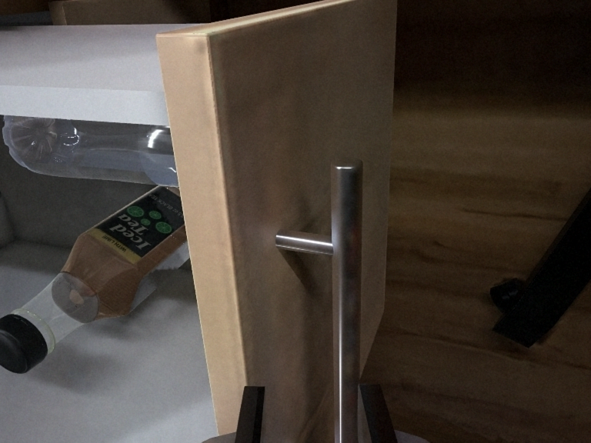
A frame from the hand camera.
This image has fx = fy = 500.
In camera coordinates, the brown bottle at (118, 243) has a depth of 40.5 centimeters.
In camera coordinates, the spot at (537, 43) has a depth of 70.2 centimeters.
In camera coordinates, the spot at (33, 71) has a depth of 22.6 centimeters.
In camera coordinates, the spot at (519, 201) has a depth of 80.3 centimeters.
In camera coordinates, the spot at (267, 188) has a depth of 19.4 centimeters.
In camera coordinates, the spot at (335, 0) has a depth of 27.4 centimeters.
Between the spot at (514, 284) and the spot at (329, 331), the greater distance from the camera belongs to the spot at (514, 284).
